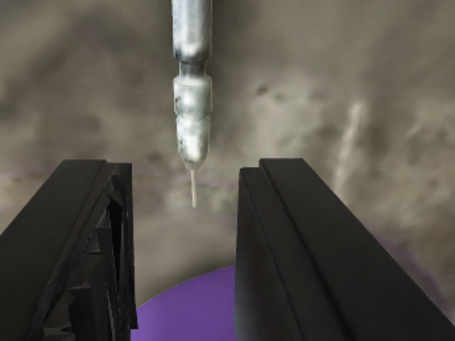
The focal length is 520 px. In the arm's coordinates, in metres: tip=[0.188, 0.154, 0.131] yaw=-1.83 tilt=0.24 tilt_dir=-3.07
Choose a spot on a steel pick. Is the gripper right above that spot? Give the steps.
Steel pick: at (185, 36)
Going straight down, the gripper lands at: (164, 119)
Error right in the picture ≈ 0.005 m
Error up in the picture ≈ 0.022 m
Picture right, in the arm's axes = (cos(yaw), sin(yaw)) = (cos(-1.83), sin(-1.83)) = (-0.256, -0.967)
Picture up, in the arm's axes = (-sin(yaw), cos(yaw)) = (0.967, -0.256)
Move = error right × picture right + error up × picture up = 0.005 × (-0.256, -0.967) + 0.022 × (0.967, -0.256) = (0.020, -0.010) m
Target = tip + move = (0.188, 0.154) + (0.020, -0.010) = (0.208, 0.144) m
Distance to move = √(0.020² + (-0.010)²) = 0.022 m
Lined up (within 0.02 m)? 0.022 ≥ 0.02, so no
